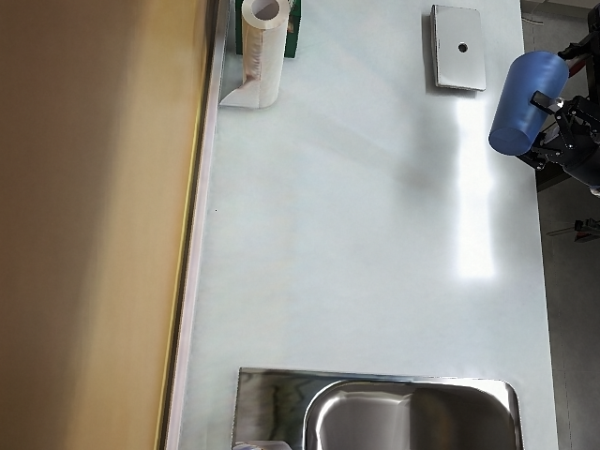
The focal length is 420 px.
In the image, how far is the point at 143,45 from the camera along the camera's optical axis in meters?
0.357

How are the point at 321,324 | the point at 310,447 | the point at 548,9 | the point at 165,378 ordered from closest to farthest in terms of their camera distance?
the point at 165,378 → the point at 321,324 → the point at 310,447 → the point at 548,9

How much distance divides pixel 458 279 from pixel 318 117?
0.377 metres

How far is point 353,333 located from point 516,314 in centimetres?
28.8

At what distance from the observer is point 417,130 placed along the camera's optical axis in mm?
787

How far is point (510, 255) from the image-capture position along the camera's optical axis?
75.2cm

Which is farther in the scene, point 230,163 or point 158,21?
point 230,163

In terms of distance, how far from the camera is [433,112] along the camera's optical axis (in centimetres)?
80.1

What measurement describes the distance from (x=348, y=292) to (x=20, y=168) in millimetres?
567

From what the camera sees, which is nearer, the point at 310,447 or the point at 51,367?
the point at 51,367

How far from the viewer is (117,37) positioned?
11.53 inches

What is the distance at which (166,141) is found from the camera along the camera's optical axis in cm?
47.7

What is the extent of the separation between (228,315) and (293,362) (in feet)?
0.412

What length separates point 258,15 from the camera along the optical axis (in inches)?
23.24

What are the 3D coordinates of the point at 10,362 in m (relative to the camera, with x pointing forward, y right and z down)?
(0.192, -0.131, 0.062)

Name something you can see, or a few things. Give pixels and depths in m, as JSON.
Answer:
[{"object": "tray", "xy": [436, 57], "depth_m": 0.802}, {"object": "white paper towel roll", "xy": [259, 92], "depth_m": 0.697}, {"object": "blue cup", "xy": [524, 81], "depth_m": 0.630}]

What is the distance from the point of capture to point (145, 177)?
401 millimetres

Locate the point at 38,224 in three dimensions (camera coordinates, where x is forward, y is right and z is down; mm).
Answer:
(207, -127, 0)
